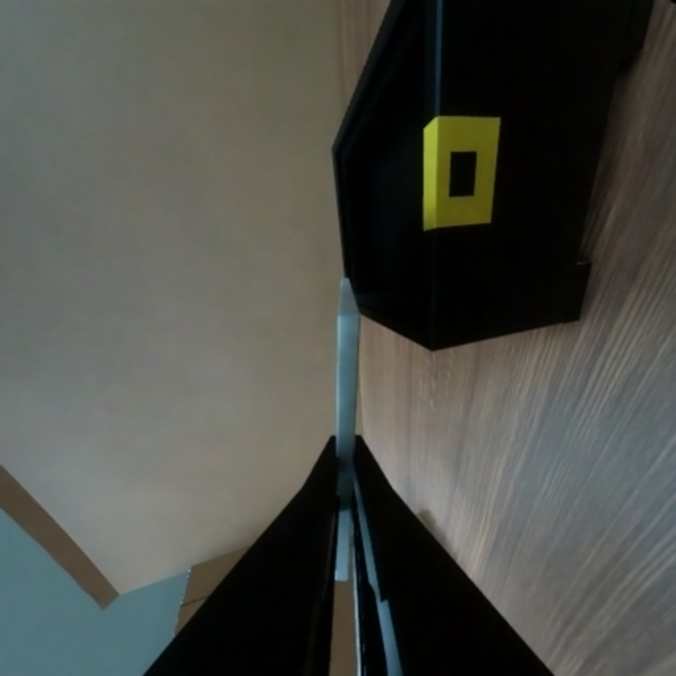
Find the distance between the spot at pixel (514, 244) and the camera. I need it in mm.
Roughly 95 millimeters
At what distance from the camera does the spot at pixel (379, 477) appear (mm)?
Roughly 61 millimeters
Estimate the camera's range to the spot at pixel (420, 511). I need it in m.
Roughly 0.360 meters
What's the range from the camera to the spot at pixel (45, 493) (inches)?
Roughly 18.8 inches
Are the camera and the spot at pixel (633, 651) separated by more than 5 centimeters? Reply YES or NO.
YES
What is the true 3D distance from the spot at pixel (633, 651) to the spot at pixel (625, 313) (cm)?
Roughly 18.9 centimeters
